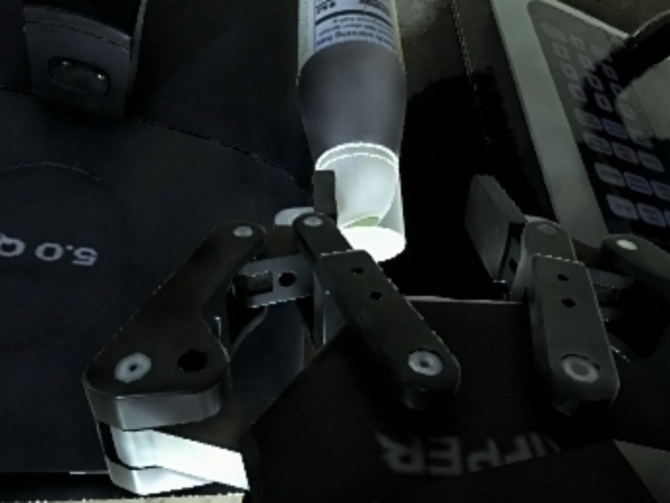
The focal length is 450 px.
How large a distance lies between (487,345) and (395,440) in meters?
0.029

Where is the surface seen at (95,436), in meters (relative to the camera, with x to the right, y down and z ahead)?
(-0.074, 0.054, 0.143)

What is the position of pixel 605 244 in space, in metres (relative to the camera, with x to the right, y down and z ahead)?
(0.070, -0.004, 0.123)

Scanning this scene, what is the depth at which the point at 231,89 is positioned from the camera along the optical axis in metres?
0.208

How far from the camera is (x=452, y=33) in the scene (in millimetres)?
269

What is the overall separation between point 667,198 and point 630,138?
0.113 feet

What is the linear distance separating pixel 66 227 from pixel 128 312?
0.038 m

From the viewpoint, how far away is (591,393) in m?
0.074

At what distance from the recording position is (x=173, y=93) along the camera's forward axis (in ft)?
0.625

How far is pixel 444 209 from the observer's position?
0.835 ft

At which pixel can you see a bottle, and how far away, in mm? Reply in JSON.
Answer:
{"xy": [334, 22], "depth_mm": 196}

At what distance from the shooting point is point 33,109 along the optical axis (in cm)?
16.2

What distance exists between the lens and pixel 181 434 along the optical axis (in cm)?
7.9

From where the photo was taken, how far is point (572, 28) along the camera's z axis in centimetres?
25.5
